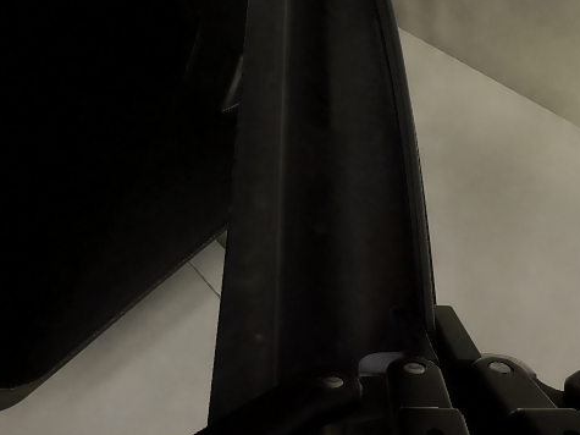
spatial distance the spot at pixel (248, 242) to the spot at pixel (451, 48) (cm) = 93.9
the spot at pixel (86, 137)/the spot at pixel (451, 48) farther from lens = spot at pixel (451, 48)
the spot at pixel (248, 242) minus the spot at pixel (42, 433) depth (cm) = -59.0
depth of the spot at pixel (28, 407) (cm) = 76.7
